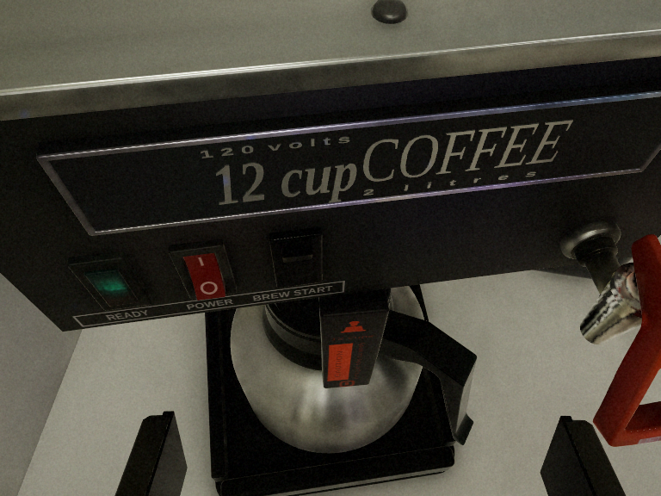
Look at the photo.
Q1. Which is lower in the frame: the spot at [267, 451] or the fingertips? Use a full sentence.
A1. The spot at [267, 451] is lower in the frame.

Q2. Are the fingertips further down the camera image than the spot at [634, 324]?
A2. Yes.

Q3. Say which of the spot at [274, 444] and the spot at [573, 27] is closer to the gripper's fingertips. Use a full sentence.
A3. Between the spot at [274, 444] and the spot at [573, 27], my fingertips are closest to the spot at [573, 27].

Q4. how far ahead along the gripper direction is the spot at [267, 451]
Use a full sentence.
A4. Depth-wise, along the approach, the spot at [267, 451] lies in front of the fingers by 20.3 cm.

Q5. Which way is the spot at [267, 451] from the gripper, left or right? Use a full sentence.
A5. The spot at [267, 451] lies to the gripper's left.

